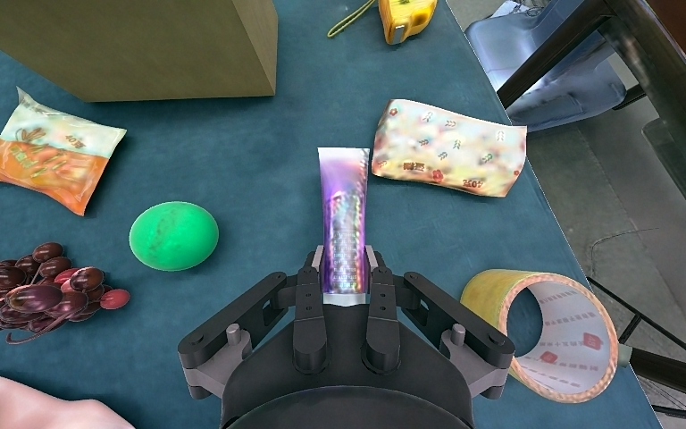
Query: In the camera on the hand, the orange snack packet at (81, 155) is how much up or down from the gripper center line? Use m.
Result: Up 0.083 m
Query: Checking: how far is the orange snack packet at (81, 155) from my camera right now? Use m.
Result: About 0.216 m
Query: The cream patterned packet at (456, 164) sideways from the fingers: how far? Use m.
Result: Right 0.115 m
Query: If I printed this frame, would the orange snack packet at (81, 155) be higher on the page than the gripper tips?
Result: Yes
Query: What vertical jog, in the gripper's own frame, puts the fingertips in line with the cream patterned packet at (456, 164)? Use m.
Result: Up 0.075 m
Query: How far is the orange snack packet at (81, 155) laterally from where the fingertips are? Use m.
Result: Left 0.281 m
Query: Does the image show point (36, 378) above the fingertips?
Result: No
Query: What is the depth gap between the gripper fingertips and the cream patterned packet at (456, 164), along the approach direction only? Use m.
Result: About 0.059 m
